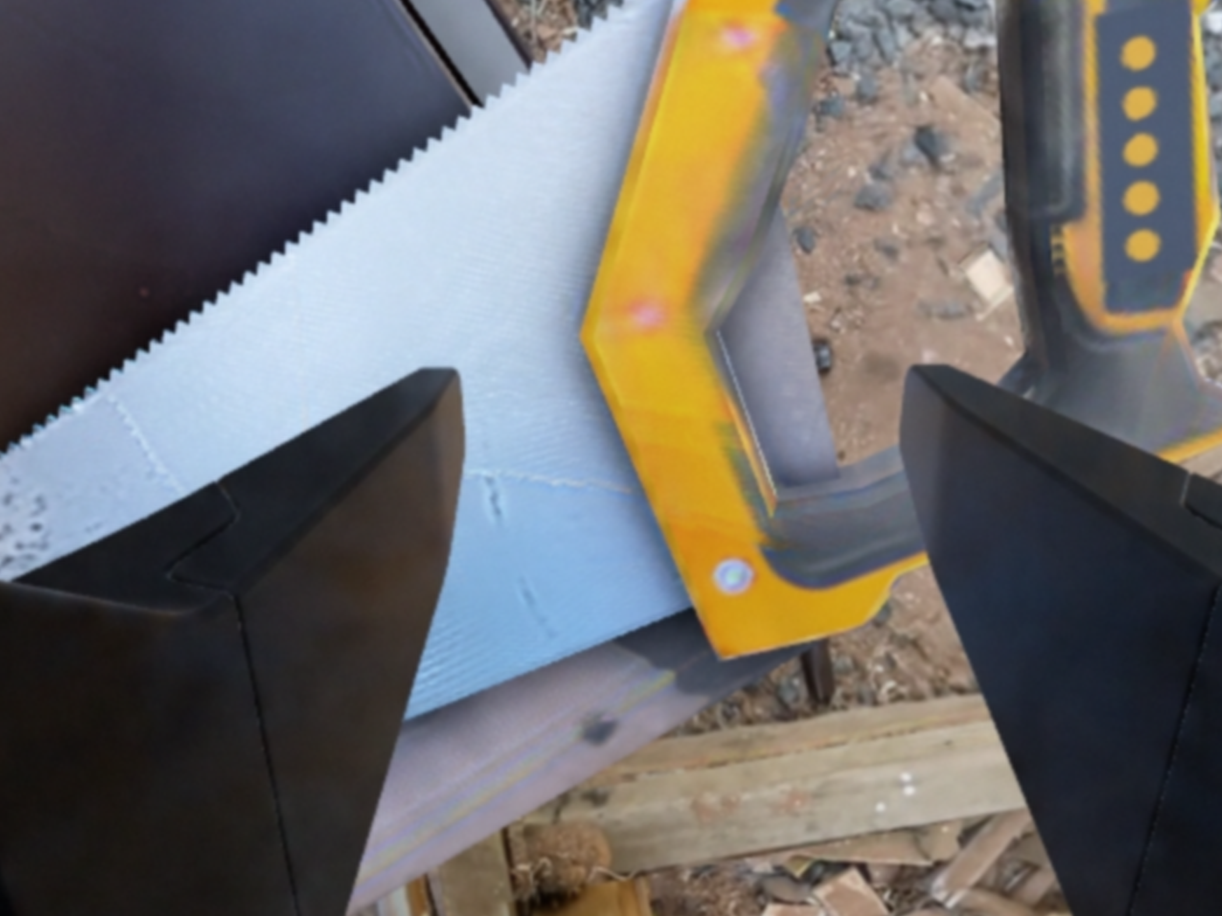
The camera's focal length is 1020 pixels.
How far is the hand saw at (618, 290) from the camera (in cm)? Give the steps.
Real size ≈ 12.9 cm
Edge pixels: (516, 86), (796, 644)
Size in pixels = √((796 - 516)² + (644 - 86)²) = 624 px
Distance from the camera = focal length · real size / size in pixels = 1020 · 12.9 / 624 = 21.1 cm
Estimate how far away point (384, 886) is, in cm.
24.9
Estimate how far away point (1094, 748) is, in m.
0.074
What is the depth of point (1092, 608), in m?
0.073
